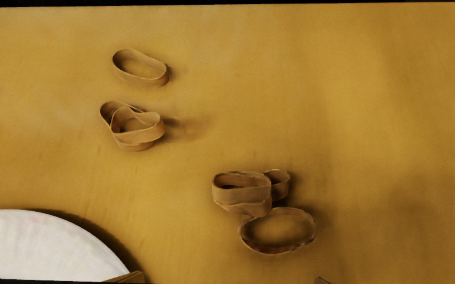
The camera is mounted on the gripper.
1. Checking alignment with the rubber band near 260,206: does the arm go left or right?
right
2. which direction should the robot hand go, and how much, to face the brown rubber band near 148,61 straight on
Round it.
7 centimetres left, 5 centimetres up
3. What is the depth gap between the gripper fingertips and the rubber band near 260,206, along the approach direction only? Round it.
6 centimetres
4. How much more must the gripper move forward for its fingers to be level with the oval rubber band near 271,250? Round it.
6 centimetres
5. does the tool need to go right to center on the oval rubber band near 271,250
Return a boolean.
true
6. distance left right from fingers to the spot at 70,238? Round it.
10 centimetres left
